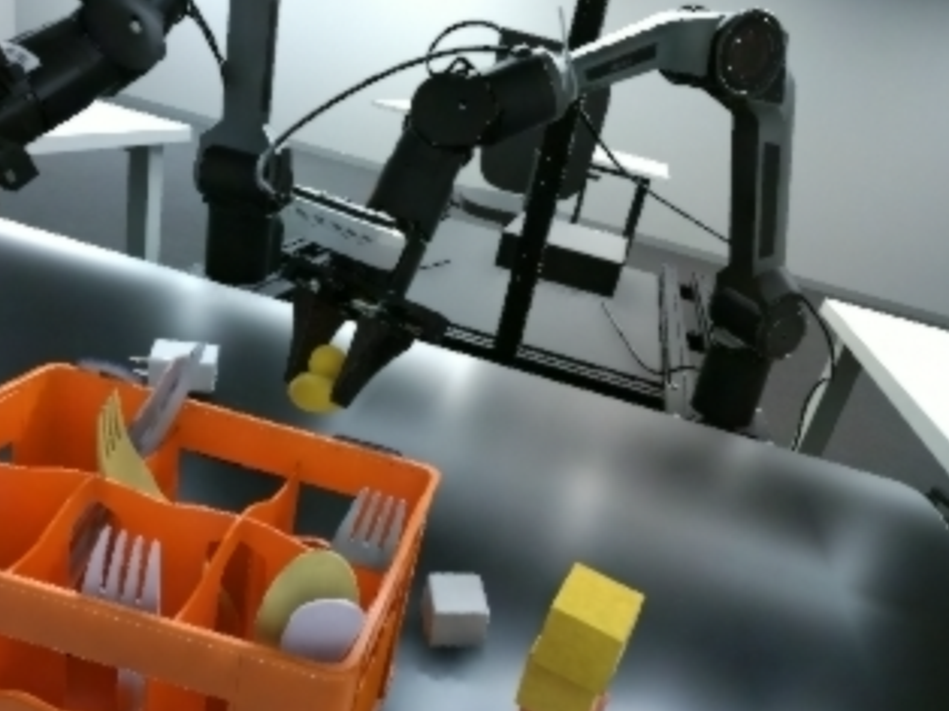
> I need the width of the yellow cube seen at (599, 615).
0.035 meters
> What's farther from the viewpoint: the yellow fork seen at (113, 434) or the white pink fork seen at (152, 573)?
The yellow fork
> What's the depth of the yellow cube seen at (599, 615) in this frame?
0.313 meters
